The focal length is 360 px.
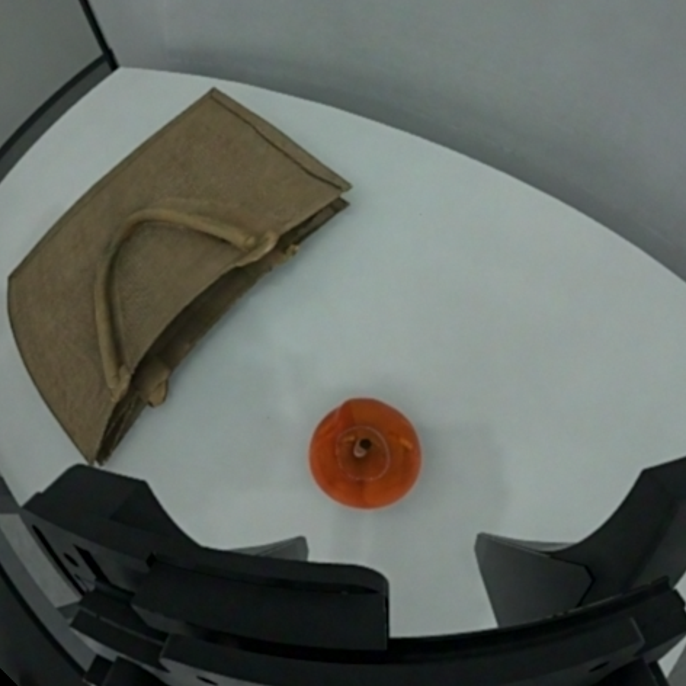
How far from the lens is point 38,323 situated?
302mm

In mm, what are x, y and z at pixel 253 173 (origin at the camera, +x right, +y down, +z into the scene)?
(-95, -170, 333)

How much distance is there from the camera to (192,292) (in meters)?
0.280

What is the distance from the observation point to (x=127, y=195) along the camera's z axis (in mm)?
345

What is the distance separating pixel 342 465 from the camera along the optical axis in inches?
8.20

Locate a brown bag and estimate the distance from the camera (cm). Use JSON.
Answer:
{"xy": [79, 297], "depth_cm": 31.1}

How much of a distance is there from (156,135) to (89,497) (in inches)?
18.61

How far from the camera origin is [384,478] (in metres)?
0.218

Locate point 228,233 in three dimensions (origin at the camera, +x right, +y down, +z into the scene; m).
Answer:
(-0.098, -0.091, 0.287)

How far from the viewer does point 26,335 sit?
298 mm

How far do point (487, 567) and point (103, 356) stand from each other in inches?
12.15

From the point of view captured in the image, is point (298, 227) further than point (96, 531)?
Yes

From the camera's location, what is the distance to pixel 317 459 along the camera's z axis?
0.236 metres

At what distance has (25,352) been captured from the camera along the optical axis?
293 millimetres

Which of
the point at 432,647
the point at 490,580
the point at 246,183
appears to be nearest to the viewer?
the point at 432,647

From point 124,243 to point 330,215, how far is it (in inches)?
8.88

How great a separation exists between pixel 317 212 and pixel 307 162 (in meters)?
0.063

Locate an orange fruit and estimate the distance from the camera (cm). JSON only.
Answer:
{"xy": [356, 470], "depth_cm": 20.5}

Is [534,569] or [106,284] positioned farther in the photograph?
[106,284]
